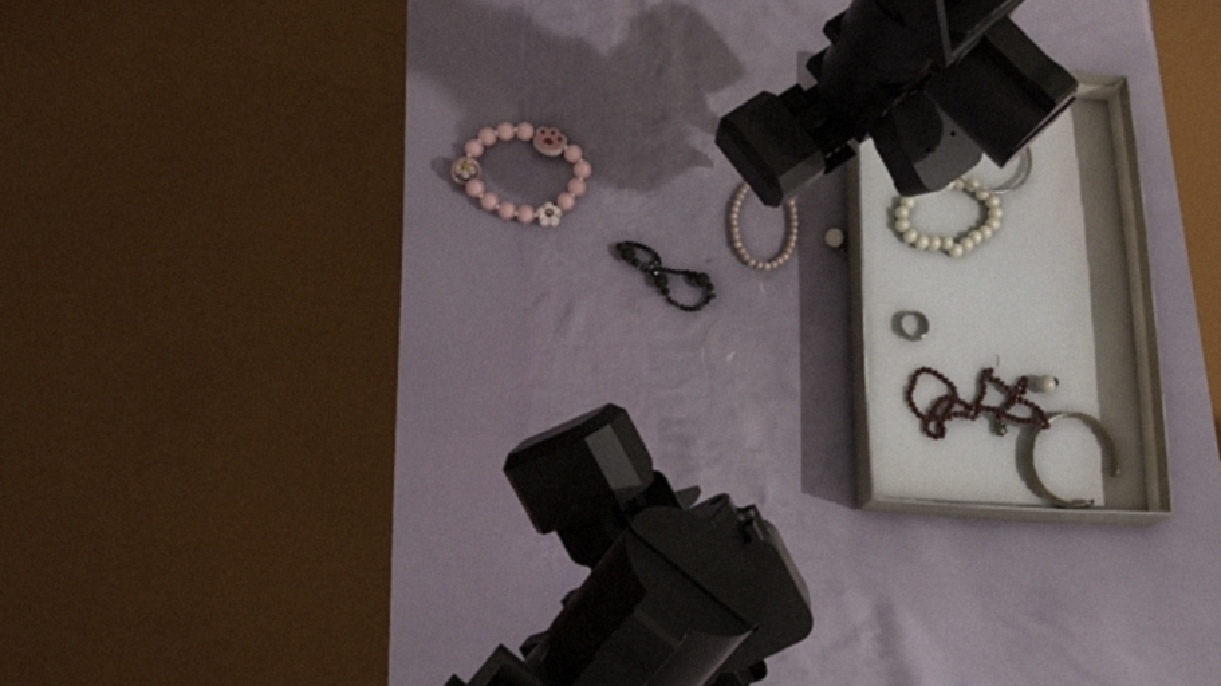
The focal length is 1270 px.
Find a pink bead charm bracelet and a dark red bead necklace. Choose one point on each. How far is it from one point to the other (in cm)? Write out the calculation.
Pink bead charm bracelet: pixel (489, 201), depth ≈ 86.9 cm
Dark red bead necklace: pixel (1000, 430), depth ≈ 88.8 cm
Gap in the image plane ≈ 38.8 cm
Depth gap = 88.8 − 86.9 = 1.9 cm
Distance = √(gap in the image plane² + depth gap²) = √(38.8² + 1.9²) = 38.8 cm
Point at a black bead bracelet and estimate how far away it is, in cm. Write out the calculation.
Position in the image: (626, 251)
Opposite edges: (620, 257), (711, 299)
Apparent size = √((711 − 620)² + (299 − 257)²) = 100 px
Physical size ≈ 7.0 cm
Depth = focal length × physical size / apparent size = 1270 × 7.0 / 100 = 88.9 cm
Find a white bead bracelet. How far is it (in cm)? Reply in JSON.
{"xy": [936, 241], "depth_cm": 91.8}
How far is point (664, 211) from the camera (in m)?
0.903
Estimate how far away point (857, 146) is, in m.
0.905
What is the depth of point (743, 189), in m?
0.911
